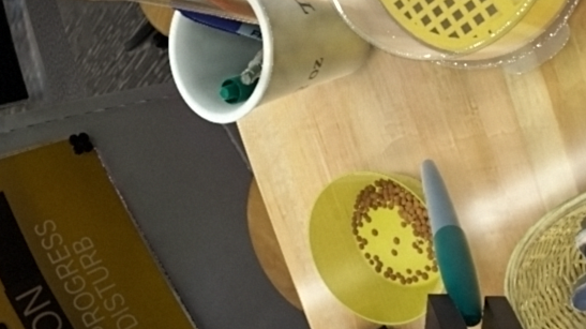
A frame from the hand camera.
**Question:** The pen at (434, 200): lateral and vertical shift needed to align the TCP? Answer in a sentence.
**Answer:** Shift it 3 millimetres to the left and 27 millimetres up.

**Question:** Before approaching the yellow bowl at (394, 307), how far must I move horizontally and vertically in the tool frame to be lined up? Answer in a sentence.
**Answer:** The sideways and vertical offset from the gripper's axis to the yellow bowl at (394, 307) is 7 millimetres to the left and 100 millimetres down.

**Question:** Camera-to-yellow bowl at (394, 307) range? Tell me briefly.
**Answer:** Approximately 438 millimetres.

